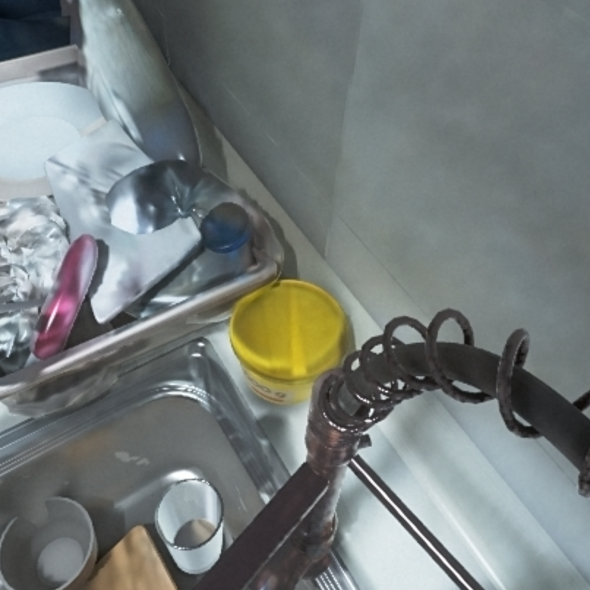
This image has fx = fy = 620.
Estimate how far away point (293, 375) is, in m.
0.62
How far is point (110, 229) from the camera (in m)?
0.67
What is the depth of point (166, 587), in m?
0.65
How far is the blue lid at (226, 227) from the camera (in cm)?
66.6
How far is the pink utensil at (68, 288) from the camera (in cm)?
58.3
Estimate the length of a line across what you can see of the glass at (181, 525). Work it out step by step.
Actual size ≈ 6.7 cm
Edges: (155, 525), (222, 525)
Size in pixels = 222 − 155 = 67 px
